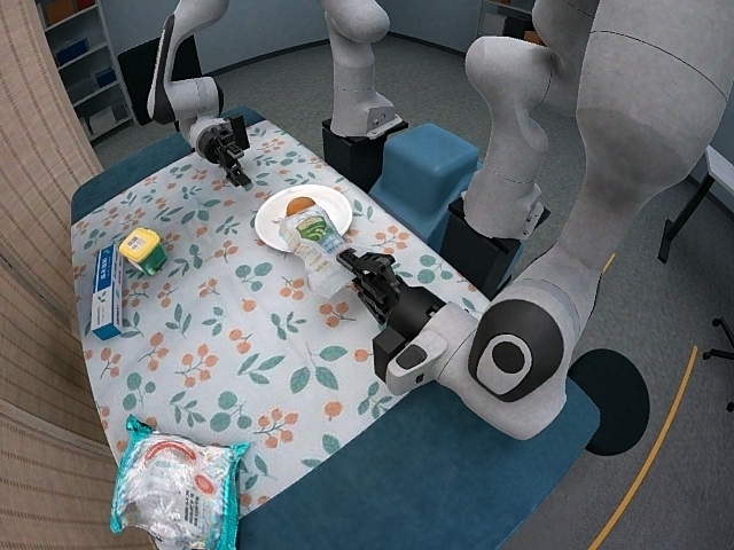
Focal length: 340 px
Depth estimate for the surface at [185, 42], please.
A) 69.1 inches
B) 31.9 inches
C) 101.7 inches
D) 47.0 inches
D
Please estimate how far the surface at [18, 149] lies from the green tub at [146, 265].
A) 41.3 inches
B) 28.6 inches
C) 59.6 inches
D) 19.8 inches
B
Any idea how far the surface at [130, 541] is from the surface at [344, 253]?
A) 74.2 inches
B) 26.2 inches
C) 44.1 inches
C
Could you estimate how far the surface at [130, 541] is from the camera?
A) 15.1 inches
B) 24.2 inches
B
